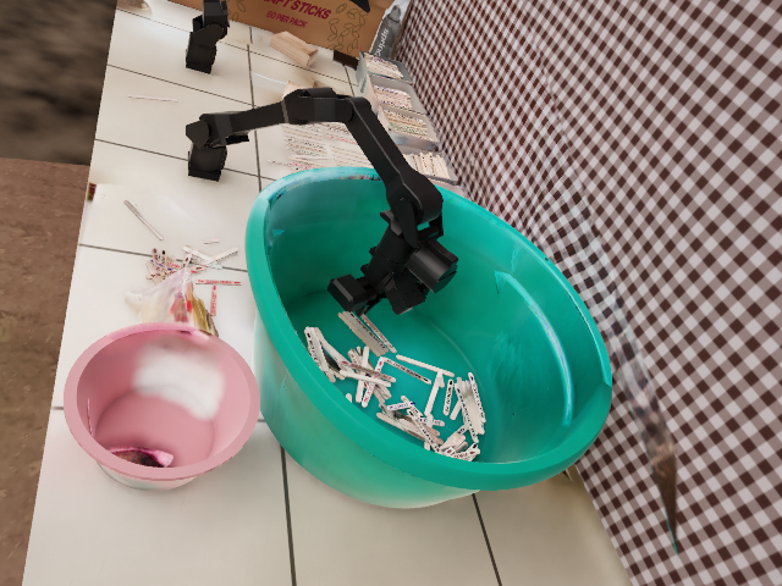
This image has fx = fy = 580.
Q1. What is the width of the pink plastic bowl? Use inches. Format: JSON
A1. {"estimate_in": 9}

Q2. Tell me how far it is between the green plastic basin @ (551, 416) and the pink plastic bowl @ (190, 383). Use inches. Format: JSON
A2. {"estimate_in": 21}

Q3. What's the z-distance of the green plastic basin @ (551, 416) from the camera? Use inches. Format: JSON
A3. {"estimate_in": 35}

